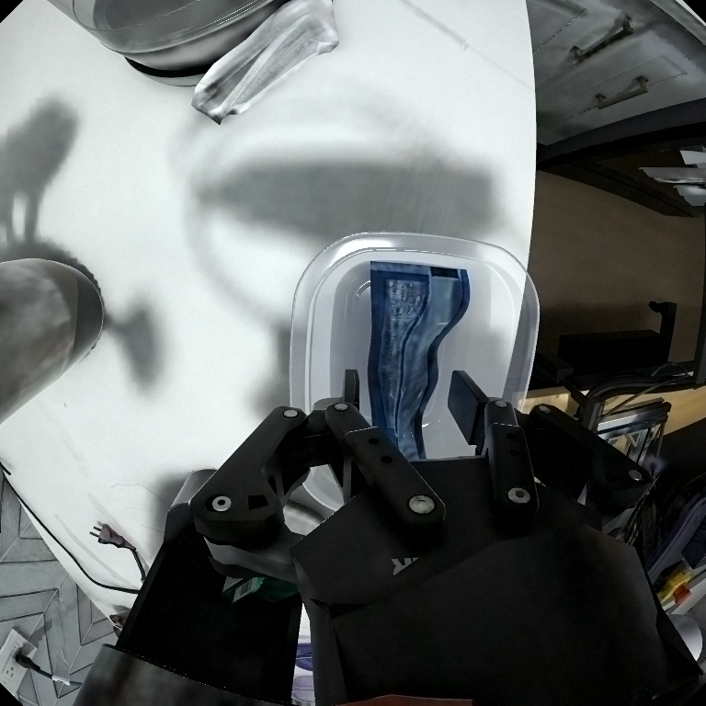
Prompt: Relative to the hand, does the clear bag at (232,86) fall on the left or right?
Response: left

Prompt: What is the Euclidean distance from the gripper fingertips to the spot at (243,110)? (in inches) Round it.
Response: 8 inches

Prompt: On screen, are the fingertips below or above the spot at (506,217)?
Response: below

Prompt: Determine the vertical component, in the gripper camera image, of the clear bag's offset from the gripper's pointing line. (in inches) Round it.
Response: 7 inches up

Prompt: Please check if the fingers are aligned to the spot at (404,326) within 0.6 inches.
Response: no

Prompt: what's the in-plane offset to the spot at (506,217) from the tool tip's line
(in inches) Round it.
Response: 3 inches to the right; 4 inches up

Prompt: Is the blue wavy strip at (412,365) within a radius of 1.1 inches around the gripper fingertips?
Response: yes

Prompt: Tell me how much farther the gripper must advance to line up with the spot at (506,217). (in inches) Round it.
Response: 2 inches

